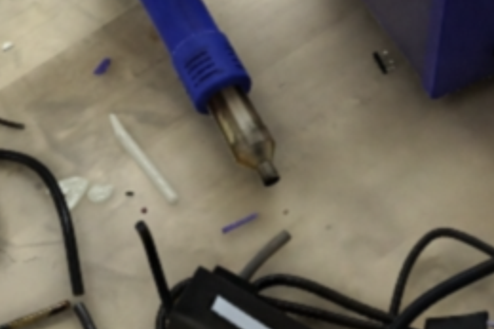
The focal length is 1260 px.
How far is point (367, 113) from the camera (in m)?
0.74
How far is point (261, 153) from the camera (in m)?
0.70
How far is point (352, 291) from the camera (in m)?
0.67
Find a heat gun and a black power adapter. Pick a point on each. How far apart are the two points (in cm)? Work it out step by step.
Heat gun: at (183, 12), depth ≈ 74.2 cm
Black power adapter: at (211, 314), depth ≈ 61.9 cm
Gap across the image ≈ 15.2 cm
Depth gap = 74.2 - 61.9 = 12.3 cm
Total distance = √(gap across the image² + depth gap²) = √(15.2² + 12.3²) = 19.6 cm
